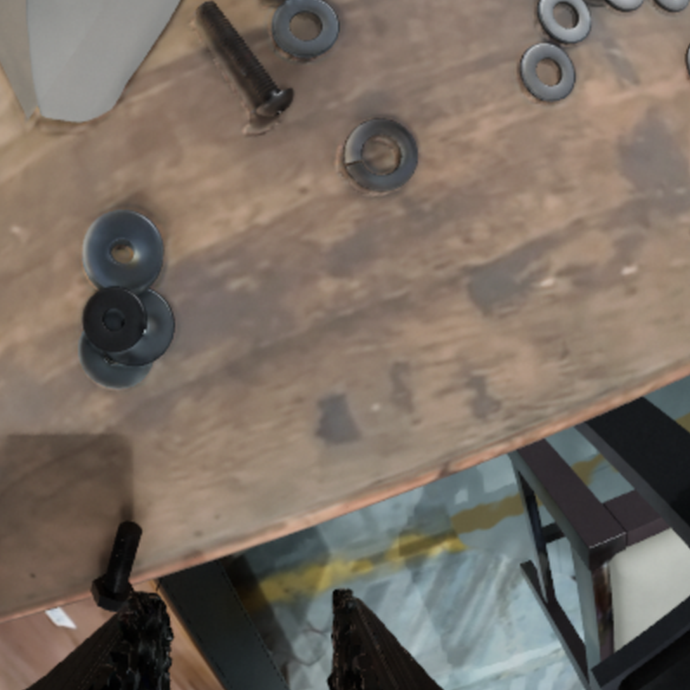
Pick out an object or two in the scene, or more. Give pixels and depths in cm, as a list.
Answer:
- dark grey washer (160, 337): 14.5 cm

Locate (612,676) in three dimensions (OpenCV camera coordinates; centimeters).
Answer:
(12.5, 14.3, 21.0)

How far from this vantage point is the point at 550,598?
1.002 meters

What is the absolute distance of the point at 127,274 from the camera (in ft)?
0.454

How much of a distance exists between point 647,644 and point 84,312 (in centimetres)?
25.9

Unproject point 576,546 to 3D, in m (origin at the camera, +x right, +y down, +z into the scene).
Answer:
(0.290, 0.238, 0.641)

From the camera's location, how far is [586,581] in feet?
2.113

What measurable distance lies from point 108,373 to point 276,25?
0.100m

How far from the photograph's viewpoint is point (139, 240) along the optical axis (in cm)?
13.6

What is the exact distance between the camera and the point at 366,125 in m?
0.136

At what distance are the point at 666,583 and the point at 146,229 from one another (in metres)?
0.712

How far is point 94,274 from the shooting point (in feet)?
0.451

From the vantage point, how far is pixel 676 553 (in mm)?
589

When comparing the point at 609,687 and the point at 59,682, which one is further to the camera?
the point at 609,687

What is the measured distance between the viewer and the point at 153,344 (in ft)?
0.474

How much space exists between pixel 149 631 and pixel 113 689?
2.0 centimetres
